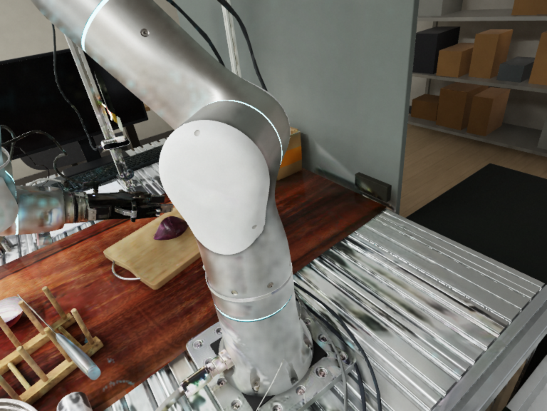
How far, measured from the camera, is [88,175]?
4.347 feet

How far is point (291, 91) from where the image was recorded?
1.14m

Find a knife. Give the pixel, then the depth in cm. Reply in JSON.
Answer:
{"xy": [86, 366], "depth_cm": 52.5}

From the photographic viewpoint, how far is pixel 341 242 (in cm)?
85.0

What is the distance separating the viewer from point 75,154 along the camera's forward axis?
6.575 ft

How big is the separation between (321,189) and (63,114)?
104.6 cm

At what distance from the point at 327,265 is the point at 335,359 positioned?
0.25 m

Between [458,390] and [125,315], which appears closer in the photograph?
[458,390]

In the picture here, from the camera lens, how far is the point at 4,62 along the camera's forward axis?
3.891ft

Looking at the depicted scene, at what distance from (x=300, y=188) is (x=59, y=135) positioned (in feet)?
3.26

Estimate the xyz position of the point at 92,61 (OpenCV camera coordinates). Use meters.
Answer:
(-0.699, -0.553, 1.333)

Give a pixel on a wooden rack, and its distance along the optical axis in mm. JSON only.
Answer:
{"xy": [60, 373], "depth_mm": 615}

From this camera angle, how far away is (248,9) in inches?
44.93

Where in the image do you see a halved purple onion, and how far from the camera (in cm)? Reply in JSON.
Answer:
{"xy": [181, 223], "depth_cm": 93.1}

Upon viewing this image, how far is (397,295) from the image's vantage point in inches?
27.36

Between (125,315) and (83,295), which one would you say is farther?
(83,295)

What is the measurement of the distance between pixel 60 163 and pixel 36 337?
1.58 metres

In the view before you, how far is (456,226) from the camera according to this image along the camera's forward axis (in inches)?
37.13

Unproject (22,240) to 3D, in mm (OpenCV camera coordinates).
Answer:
(-748, 105, 1029)

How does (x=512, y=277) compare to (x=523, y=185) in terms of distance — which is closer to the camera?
(x=512, y=277)
